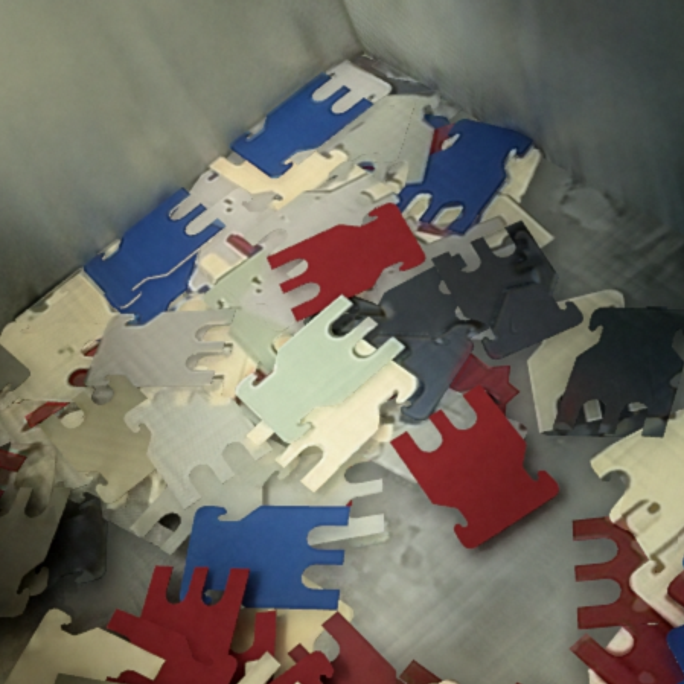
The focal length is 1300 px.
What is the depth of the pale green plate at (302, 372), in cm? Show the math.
Physical span ~ 8.0 cm
Opposite edges: (260, 418), (373, 321)
Apparent span = sqrt((373 - 260)**2 + (418 - 321)**2) = 149 px
Depth = focal length * physical span / apparent span = 1300 * 8.0 / 149 = 69.8 cm
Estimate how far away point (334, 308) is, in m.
0.707
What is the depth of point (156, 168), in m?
0.794
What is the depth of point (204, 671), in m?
0.606
